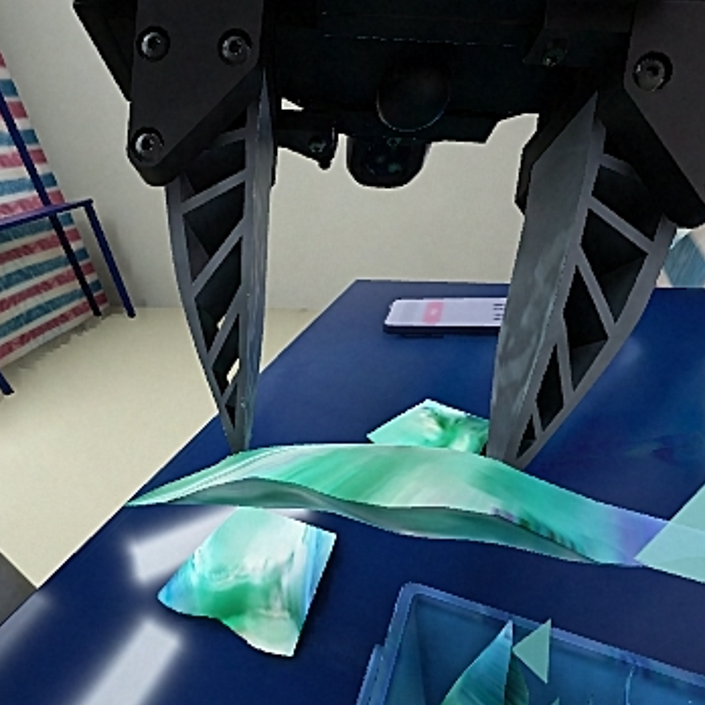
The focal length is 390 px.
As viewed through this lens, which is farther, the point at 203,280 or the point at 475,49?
the point at 475,49

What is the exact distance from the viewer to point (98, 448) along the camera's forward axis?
1392mm

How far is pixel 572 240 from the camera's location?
91 mm

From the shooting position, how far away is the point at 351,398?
0.316m

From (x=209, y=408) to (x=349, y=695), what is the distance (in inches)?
64.67

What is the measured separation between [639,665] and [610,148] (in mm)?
129

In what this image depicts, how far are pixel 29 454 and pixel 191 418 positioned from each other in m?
0.703

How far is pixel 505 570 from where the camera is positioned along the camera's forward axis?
17.9cm

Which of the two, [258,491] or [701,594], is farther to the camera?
[701,594]

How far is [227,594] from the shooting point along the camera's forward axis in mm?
153

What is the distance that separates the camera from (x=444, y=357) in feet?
1.202

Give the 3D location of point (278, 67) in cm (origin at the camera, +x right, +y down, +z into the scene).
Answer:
(-1.9, -5.8, 10.2)

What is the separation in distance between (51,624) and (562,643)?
21.7 cm

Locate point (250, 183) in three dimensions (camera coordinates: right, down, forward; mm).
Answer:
(-22, -30, 85)

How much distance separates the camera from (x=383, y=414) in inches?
11.56

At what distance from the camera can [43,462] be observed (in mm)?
1318

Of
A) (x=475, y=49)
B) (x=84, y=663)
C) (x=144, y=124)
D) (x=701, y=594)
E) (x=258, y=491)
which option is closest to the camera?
(x=258, y=491)

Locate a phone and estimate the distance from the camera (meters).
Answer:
(428, 312), 0.431 meters
